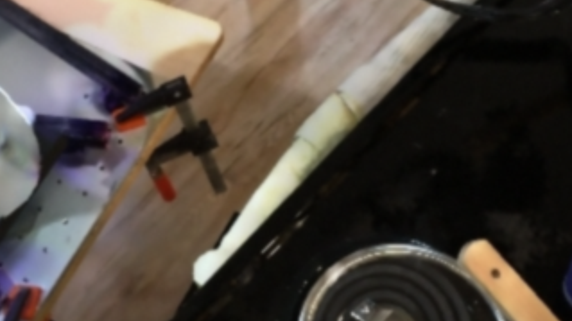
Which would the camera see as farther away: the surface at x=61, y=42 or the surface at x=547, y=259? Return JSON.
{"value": "surface at x=61, y=42"}
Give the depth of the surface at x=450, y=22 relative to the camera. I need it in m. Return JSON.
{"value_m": 0.953}
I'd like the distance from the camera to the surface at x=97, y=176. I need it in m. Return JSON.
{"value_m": 0.957}
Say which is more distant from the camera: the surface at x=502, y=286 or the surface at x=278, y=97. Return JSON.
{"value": "surface at x=278, y=97"}
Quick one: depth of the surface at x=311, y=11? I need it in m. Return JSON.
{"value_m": 2.055}
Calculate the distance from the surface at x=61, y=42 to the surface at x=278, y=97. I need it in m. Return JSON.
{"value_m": 0.935}
